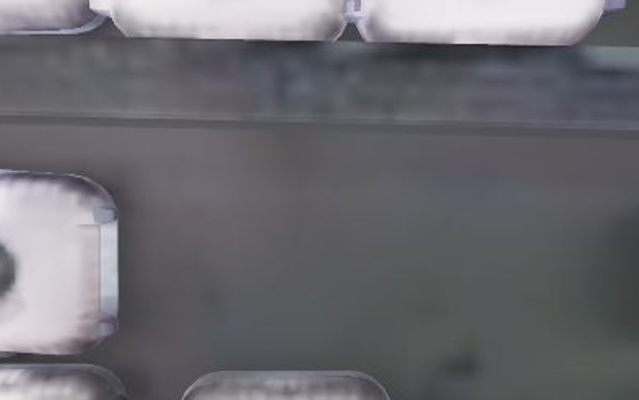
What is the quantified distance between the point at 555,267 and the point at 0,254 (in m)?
0.112

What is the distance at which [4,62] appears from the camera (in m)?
0.075

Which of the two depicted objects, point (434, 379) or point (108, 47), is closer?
point (108, 47)

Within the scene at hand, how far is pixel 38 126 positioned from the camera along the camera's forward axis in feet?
0.309

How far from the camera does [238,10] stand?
81mm

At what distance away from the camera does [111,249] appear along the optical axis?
0.297 ft

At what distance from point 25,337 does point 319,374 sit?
0.194ft

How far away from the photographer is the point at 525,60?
73 millimetres

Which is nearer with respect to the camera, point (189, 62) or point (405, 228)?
point (189, 62)

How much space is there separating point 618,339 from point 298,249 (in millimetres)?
72

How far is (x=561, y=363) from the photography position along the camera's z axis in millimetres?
96

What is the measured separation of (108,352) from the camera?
0.319ft

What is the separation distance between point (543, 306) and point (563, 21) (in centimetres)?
5.6

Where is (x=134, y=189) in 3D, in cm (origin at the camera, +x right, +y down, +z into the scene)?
(-4.0, -0.2, 9.5)

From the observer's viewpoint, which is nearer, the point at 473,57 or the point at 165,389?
the point at 473,57

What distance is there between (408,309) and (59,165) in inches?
3.19

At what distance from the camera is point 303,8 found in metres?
0.081

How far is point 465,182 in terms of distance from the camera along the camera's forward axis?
94 millimetres

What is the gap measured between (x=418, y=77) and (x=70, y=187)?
0.067 metres

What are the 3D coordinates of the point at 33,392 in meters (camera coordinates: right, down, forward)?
(-0.058, 0.039, 0.087)

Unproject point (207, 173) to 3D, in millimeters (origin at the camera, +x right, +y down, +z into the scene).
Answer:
(-24, -5, 94)
